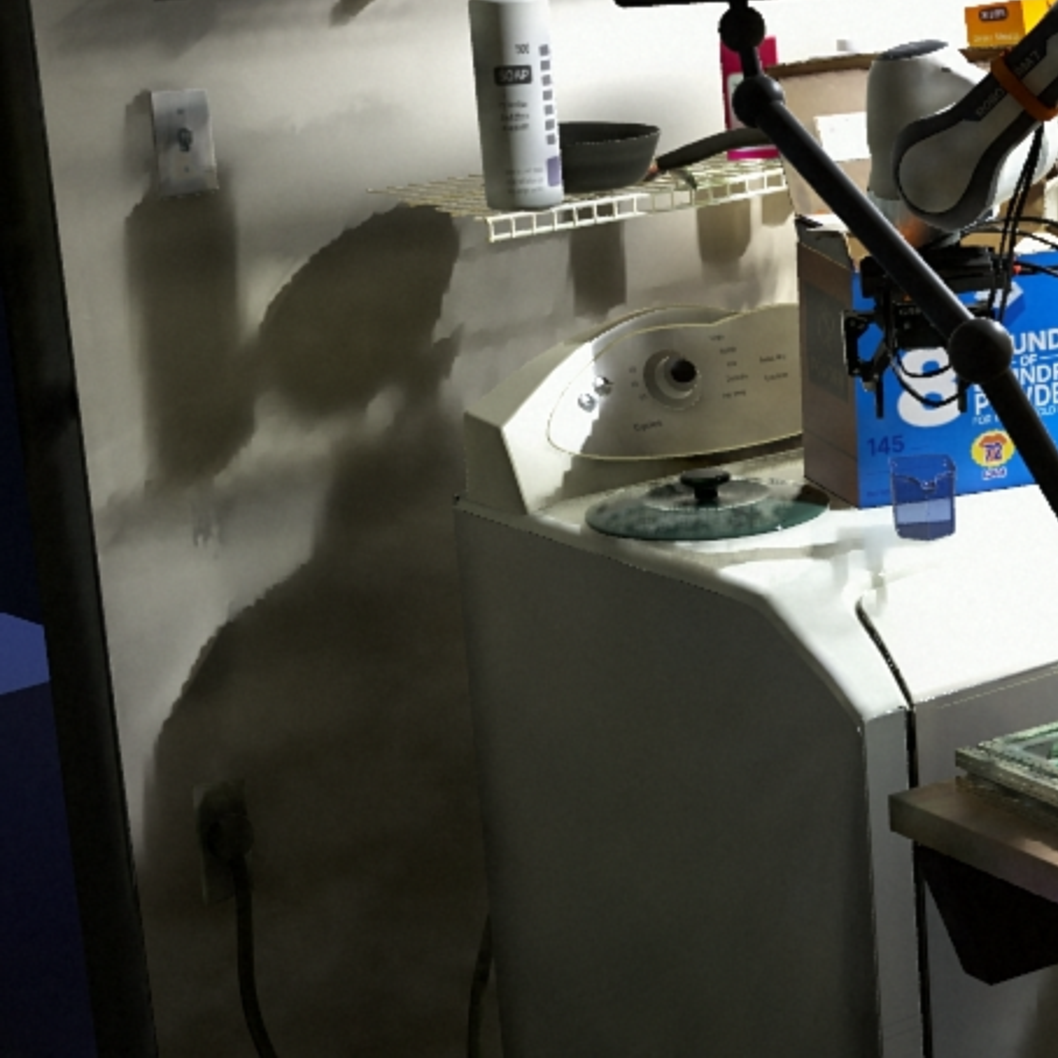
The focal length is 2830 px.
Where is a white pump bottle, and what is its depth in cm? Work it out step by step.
Location: (506, 101)
Edges: (475, 78), (554, 72)
Size in the image = √((554 − 475)² + (78 − 72)²) = 79 px
Real size ≈ 7.9 cm
Depth = focal length × real size ÷ size in the image = 2830 × 7.9 ÷ 79 = 283.0 cm
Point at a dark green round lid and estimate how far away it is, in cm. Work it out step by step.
Location: (779, 506)
Edges: (585, 512), (829, 496)
Size in the image = √((829 − 585)² + (512 − 496)²) = 245 px
Real size ≈ 24.4 cm
Depth = focal length × real size ÷ size in the image = 2830 × 24.4 ÷ 245 = 281.8 cm
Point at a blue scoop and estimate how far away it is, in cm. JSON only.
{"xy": [924, 478], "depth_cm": 273.9}
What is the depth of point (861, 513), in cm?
279.5
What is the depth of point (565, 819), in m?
2.92
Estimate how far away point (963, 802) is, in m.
2.34
